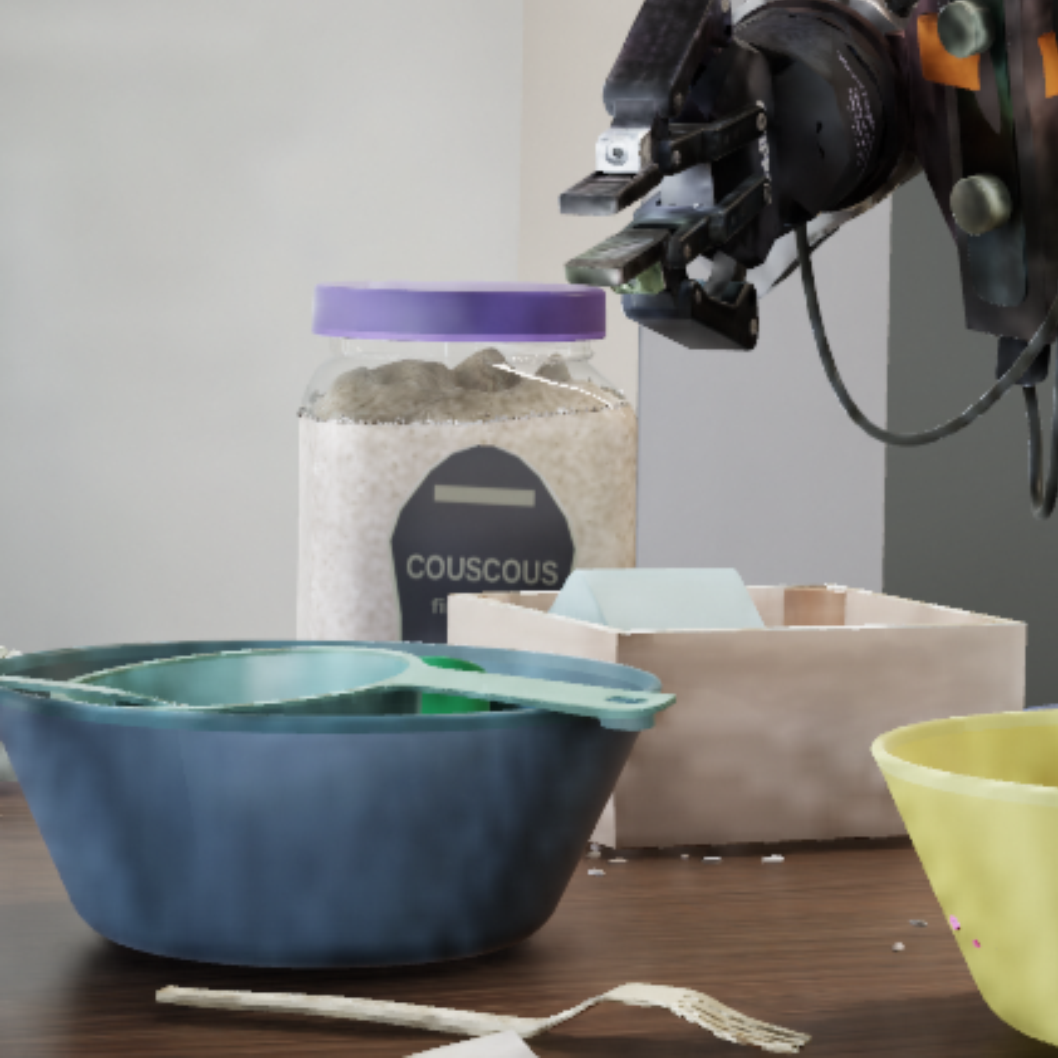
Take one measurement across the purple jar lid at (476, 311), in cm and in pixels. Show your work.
True size ≈ 9.3 cm
Edges: (311, 311), (605, 311)
Size in pixels = 605 − 311 = 294 px
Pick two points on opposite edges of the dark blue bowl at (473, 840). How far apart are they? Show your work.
True size ≈ 13.7 cm
Edges: (35, 823), (587, 840)
Size in pixels = √((587 − 35)² + (840 − 823)²) = 552 px
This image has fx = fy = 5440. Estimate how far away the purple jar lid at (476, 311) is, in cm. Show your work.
Depth = focal length × true size ÷ size in pixels = 5440 × 9.3 ÷ 294 = 172.1 cm
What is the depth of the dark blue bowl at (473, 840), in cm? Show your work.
Depth = focal length × true size ÷ size in pixels = 5440 × 13.7 ÷ 552 = 135.0 cm
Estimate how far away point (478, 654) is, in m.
1.46
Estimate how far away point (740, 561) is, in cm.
333.2
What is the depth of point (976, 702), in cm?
158.5
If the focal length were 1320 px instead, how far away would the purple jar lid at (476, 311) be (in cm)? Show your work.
Depth = focal length × true size ÷ size in pixels = 1320 × 9.3 ÷ 294 = 41.8 cm
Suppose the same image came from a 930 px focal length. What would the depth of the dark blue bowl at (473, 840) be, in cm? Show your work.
Depth = focal length × true size ÷ size in pixels = 930 × 13.7 ÷ 552 = 23.1 cm
